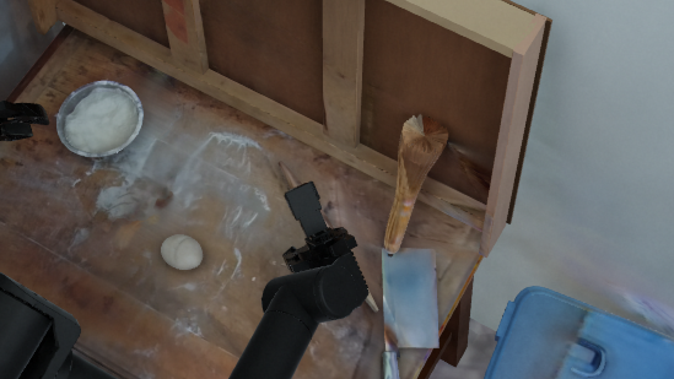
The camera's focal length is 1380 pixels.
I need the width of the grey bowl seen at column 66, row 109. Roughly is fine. 15 cm
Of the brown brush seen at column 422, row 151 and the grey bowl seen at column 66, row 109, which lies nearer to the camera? the brown brush
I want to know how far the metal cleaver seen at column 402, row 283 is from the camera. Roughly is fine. 230 cm
